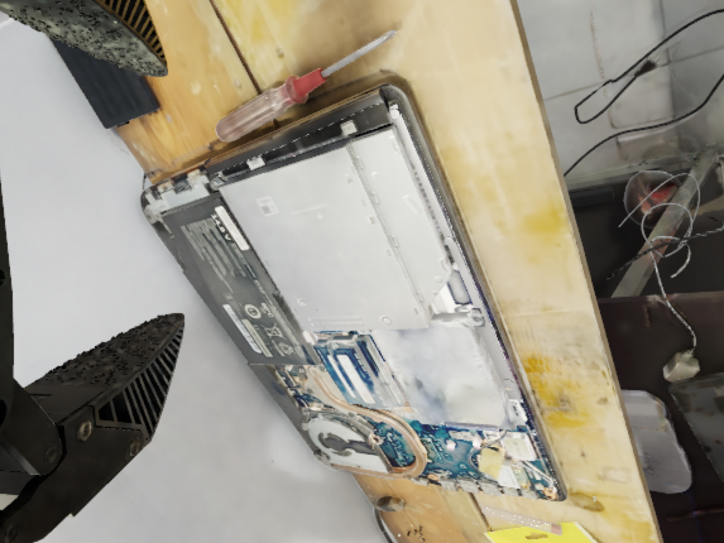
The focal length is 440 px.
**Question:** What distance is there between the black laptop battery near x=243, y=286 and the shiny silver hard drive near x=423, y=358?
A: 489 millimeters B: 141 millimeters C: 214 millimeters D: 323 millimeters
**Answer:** B

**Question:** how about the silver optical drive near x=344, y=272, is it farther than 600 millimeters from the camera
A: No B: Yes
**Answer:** A

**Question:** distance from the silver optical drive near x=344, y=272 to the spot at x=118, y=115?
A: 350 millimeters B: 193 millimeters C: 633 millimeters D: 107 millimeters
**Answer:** B

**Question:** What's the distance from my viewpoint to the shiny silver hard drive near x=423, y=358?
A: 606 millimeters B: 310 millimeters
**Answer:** B

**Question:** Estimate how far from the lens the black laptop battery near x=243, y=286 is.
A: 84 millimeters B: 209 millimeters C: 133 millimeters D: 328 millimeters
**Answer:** D

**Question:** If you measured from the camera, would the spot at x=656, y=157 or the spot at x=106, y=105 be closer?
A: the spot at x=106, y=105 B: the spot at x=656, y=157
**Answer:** A

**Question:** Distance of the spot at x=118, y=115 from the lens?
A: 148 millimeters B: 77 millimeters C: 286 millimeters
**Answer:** C

